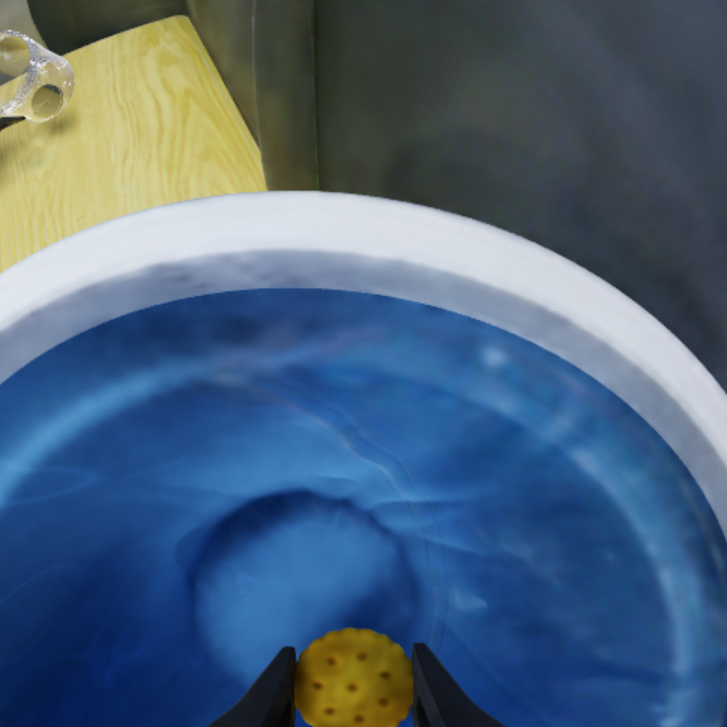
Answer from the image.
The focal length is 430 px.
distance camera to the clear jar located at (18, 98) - 24.6 centimeters.
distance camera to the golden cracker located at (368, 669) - 9.6 centimeters.
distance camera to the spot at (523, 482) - 11.3 centimeters.
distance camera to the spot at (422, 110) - 13.1 centimeters.
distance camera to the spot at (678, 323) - 9.4 centimeters.
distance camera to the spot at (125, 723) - 11.9 centimeters.
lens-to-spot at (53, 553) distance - 9.9 centimeters.
